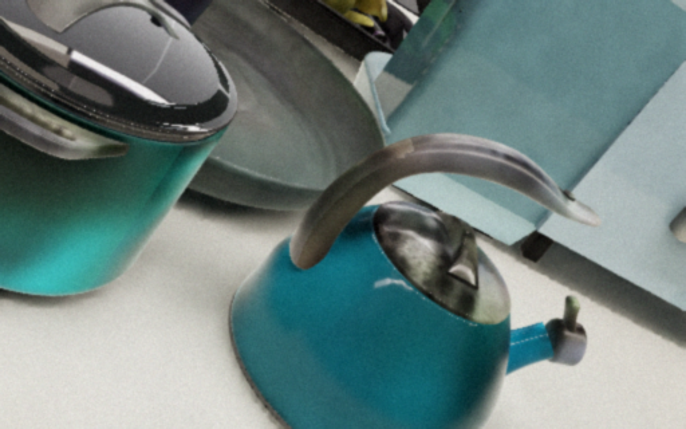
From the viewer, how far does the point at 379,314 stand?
1.095 ft

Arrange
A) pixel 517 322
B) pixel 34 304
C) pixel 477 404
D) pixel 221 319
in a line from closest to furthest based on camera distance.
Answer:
pixel 34 304 < pixel 477 404 < pixel 221 319 < pixel 517 322

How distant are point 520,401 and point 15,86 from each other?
0.316 meters

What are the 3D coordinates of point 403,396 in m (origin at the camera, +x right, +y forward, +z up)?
(0.023, 0.333, -0.069)

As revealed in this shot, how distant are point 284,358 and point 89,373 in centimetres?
7.4

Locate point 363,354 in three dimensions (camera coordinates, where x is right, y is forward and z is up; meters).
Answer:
(0.008, 0.332, -0.053)

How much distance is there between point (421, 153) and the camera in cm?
33.1

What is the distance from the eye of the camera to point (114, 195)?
29.5 centimetres

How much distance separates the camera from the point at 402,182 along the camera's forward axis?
1.916 ft

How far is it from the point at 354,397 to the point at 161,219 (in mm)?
99

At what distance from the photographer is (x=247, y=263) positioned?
0.422 meters

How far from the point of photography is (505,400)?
0.465 metres

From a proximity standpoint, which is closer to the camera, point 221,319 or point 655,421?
point 221,319

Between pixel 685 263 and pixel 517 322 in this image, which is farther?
pixel 685 263

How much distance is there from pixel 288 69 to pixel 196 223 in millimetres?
213

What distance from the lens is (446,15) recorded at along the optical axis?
550 millimetres

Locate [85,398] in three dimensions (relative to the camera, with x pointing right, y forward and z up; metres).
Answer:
(-0.088, 0.300, -0.063)

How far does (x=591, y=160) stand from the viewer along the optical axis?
1.896ft

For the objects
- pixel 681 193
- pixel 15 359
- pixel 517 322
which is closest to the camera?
pixel 15 359

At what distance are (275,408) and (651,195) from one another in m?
0.352

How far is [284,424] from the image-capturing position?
34.4cm

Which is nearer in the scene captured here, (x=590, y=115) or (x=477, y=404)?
(x=477, y=404)

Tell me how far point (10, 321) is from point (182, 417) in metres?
0.070
